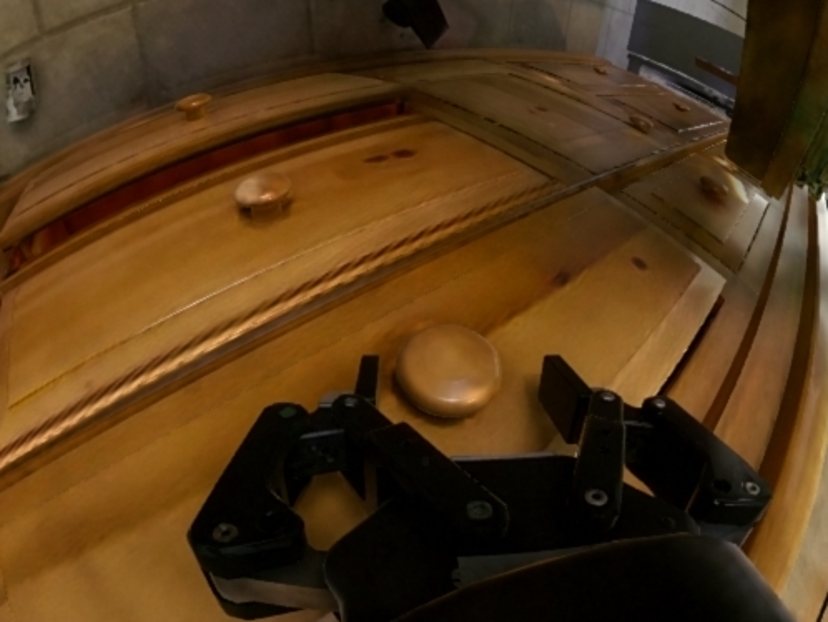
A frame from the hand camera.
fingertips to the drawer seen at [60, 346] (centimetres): 26.2
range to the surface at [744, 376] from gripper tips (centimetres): 20.2
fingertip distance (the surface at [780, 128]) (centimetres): 40.8
